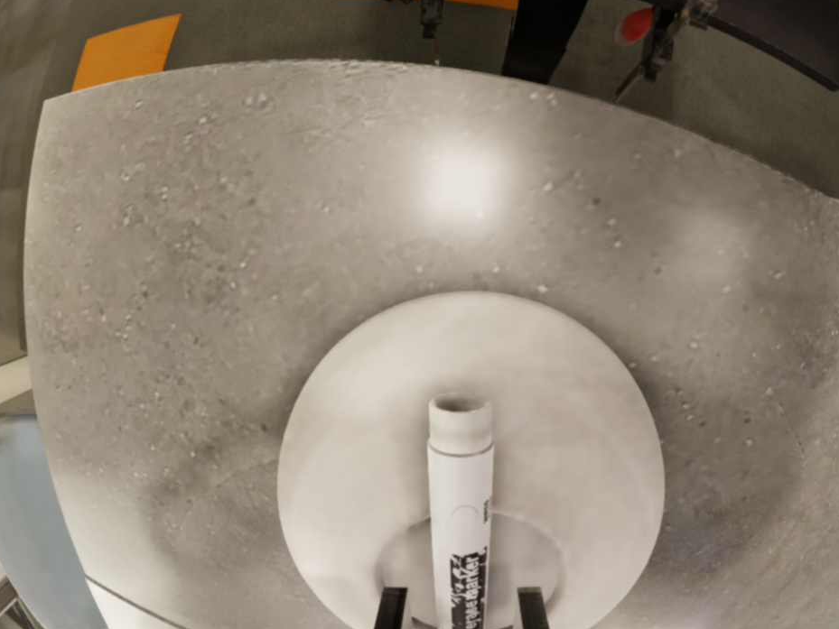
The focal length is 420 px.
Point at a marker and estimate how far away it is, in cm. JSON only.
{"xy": [469, 445], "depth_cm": 9.3}
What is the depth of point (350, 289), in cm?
16.7
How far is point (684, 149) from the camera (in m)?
0.150
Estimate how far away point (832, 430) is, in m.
0.183
